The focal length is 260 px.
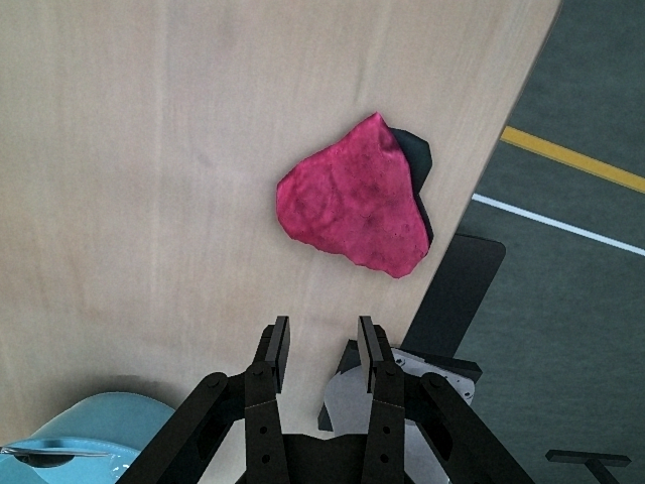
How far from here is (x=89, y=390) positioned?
1.261ft

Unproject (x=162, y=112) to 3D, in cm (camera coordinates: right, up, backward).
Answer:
(-15.4, 12.5, -25.1)

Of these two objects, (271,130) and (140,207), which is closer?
(271,130)

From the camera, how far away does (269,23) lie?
8.98 inches

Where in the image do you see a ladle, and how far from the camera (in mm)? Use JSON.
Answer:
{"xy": [33, 461], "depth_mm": 263}

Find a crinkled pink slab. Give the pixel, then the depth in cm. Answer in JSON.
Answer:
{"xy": [367, 174], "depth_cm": 25.7}

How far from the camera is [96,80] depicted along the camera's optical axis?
0.782 ft

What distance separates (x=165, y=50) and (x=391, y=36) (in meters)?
0.203

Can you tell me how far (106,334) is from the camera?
34.7 cm

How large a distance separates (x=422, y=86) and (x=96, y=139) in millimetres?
324

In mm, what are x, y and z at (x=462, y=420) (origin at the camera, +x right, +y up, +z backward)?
(52, -67, -97)

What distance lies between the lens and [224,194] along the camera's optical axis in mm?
283

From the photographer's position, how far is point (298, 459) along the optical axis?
0.087m

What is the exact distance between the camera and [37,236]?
292mm

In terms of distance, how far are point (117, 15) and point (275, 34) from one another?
133 millimetres

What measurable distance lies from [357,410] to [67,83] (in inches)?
17.95

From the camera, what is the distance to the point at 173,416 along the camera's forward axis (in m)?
0.099

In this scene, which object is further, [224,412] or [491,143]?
[491,143]

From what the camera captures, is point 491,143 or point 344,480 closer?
point 344,480
